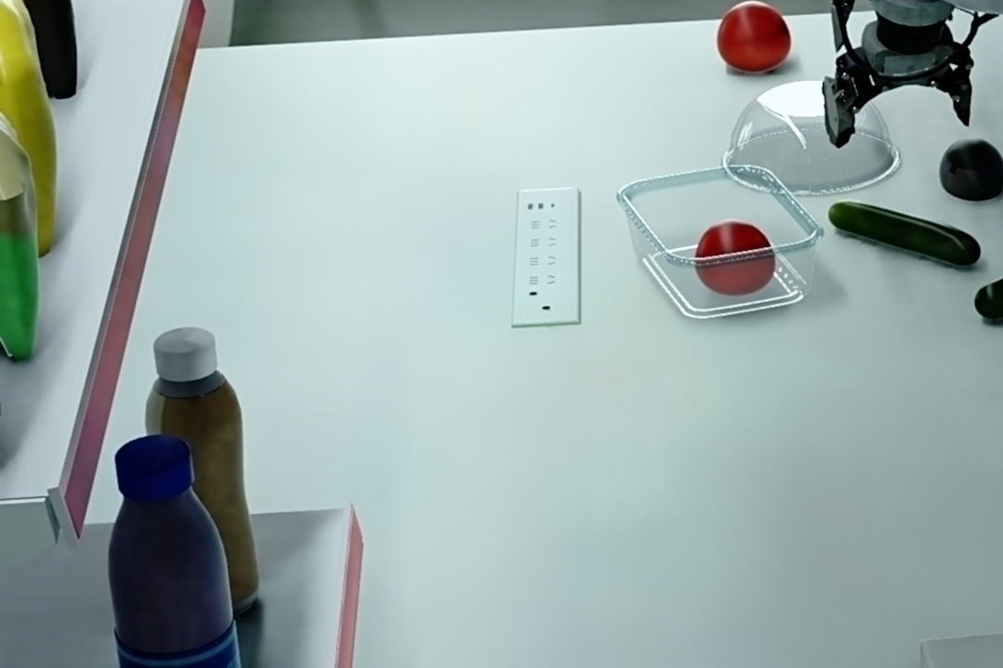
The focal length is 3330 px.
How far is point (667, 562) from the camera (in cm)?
246.7
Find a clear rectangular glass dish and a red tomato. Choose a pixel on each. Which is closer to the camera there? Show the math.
Clear rectangular glass dish: at (703, 285), depth ≈ 282.8 cm
Red tomato: at (746, 43), depth ≈ 335.1 cm
Compare the depths: 282.8 < 335.1
Answer: clear rectangular glass dish
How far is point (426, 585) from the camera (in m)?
2.456
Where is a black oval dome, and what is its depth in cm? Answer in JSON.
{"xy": [982, 166], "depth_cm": 304.9}
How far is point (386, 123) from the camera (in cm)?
331.7
